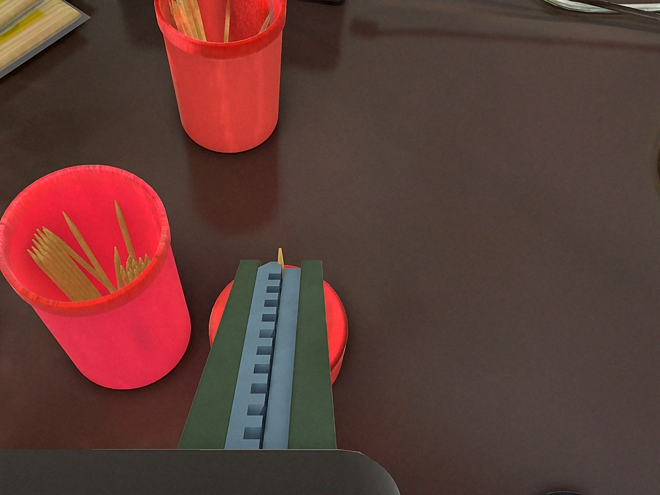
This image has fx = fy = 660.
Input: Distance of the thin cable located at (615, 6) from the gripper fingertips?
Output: Measured at the fingertips, my distance to the thin cable located at (615, 6) is 0.318 m.
